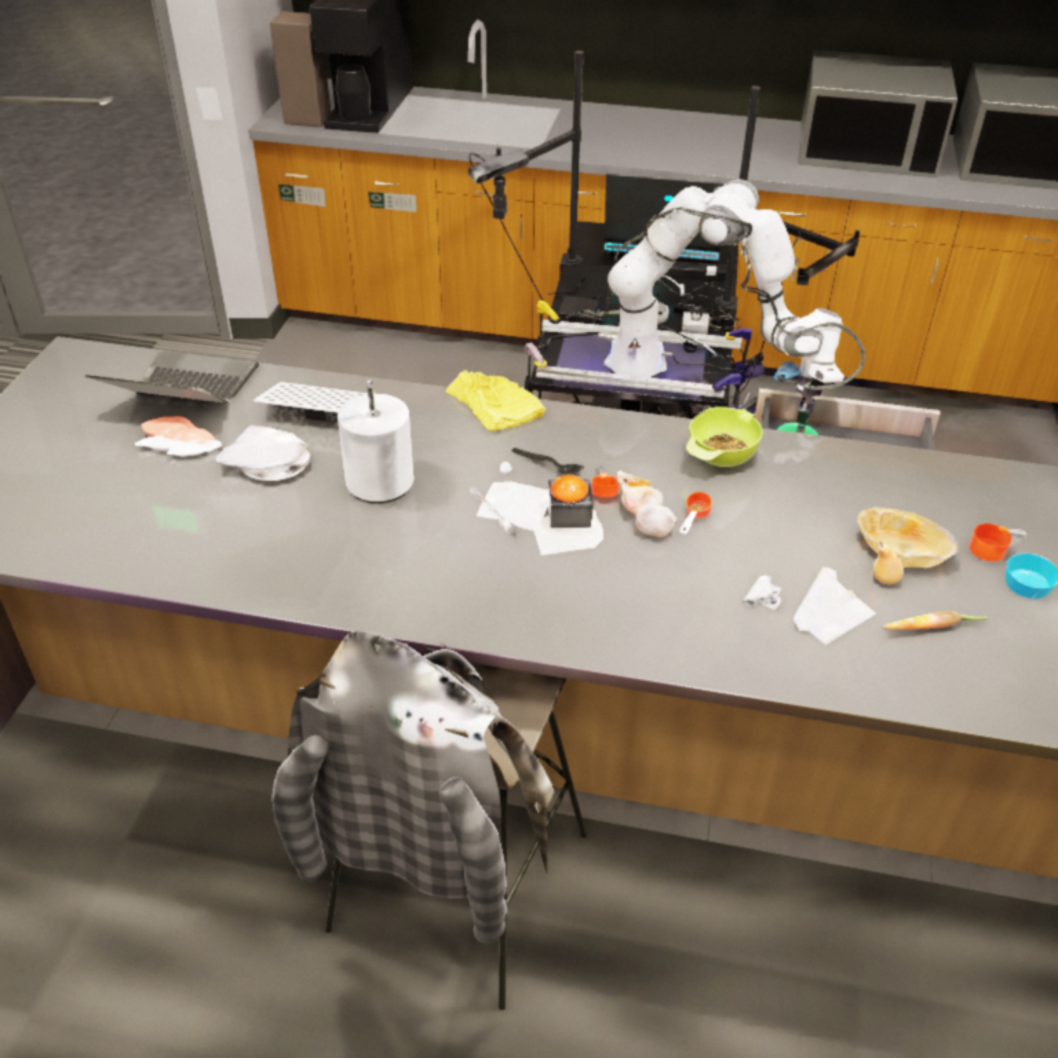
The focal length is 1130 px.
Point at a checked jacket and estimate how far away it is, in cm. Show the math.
Position in the image: (362, 762)
Opposite edges: (288, 738), (546, 828)
Size in the image = √((546 − 288)² + (828 − 738)²) = 273 px
Physical size ≈ 62.3 cm
Depth = focal length × physical size ÷ size in the image = 1130 × 62.3 ÷ 273 = 257.9 cm
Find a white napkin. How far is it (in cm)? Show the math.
Position in the image: (532, 509)
Opposite edges: (485, 497), (545, 511)
Size in the image = √((545 − 485)² + (511 − 497)²) = 62 px
Physical size ≈ 15.9 cm
Depth = focal length × physical size ÷ size in the image = 1130 × 15.9 ÷ 62 = 289.8 cm
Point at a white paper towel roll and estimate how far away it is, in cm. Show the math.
Position in the image: (367, 456)
Opposite edges: (341, 451), (410, 444)
Size in the image = √((410 − 341)² + (451 − 444)²) = 69 px
Physical size ≈ 16.7 cm
Depth = focal length × physical size ÷ size in the image = 1130 × 16.7 ÷ 69 = 273.5 cm
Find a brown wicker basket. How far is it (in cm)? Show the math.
Position in the image: (919, 540)
Opposite edges: (860, 512), (944, 559)
Size in the image = √((944 − 860)² + (559 − 512)²) = 96 px
Physical size ≈ 22.9 cm
Depth = focal length × physical size ÷ size in the image = 1130 × 22.9 ÷ 96 = 269.6 cm
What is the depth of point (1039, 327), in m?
4.42
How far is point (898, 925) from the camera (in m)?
2.98
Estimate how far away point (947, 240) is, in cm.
427.1
